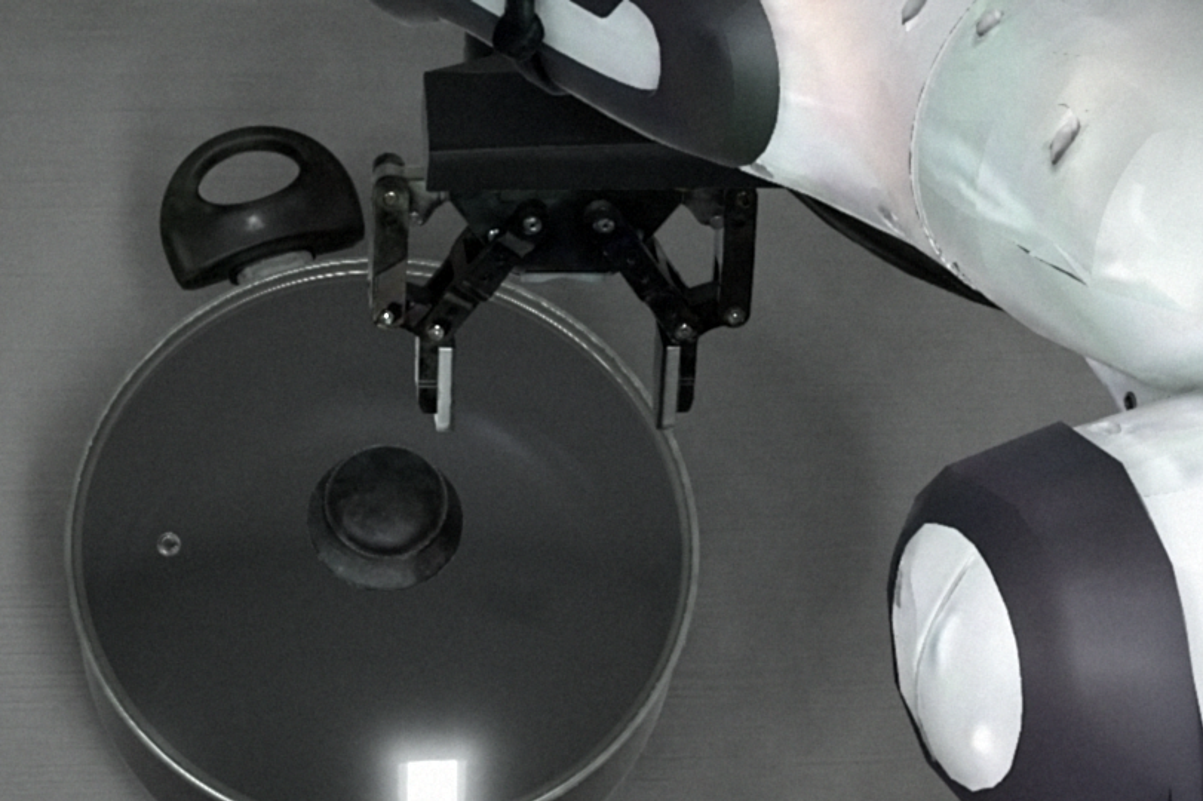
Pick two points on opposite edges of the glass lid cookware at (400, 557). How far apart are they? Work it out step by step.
True span ≈ 24.6 cm
Edge pixels: (68, 500), (694, 608)
Apparent span = sqrt((694 - 68)^2 + (608 - 500)^2) = 635 px
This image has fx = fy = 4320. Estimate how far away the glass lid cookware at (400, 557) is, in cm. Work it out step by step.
Distance = focal length * true span / apparent span = 4320 * 24.6 / 635 = 167.4 cm
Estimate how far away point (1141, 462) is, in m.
1.055
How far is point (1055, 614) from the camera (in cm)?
103.2
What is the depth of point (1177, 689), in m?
1.034
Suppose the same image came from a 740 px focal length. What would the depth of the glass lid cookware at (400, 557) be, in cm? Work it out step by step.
Distance = focal length * true span / apparent span = 740 * 24.6 / 635 = 28.7 cm
